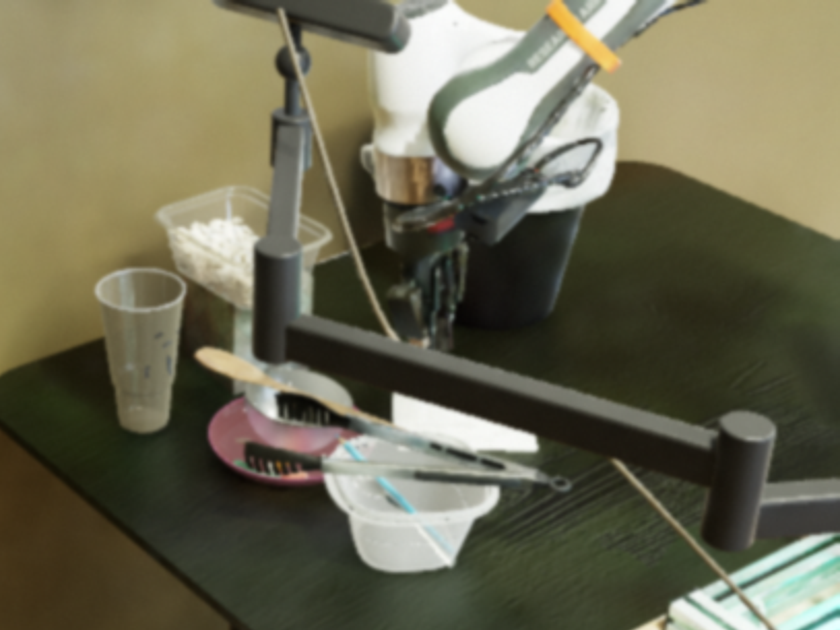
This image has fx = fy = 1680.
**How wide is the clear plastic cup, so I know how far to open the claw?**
approx. 0.08 m

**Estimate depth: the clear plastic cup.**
approx. 1.86 m

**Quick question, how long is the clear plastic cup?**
approx. 0.18 m

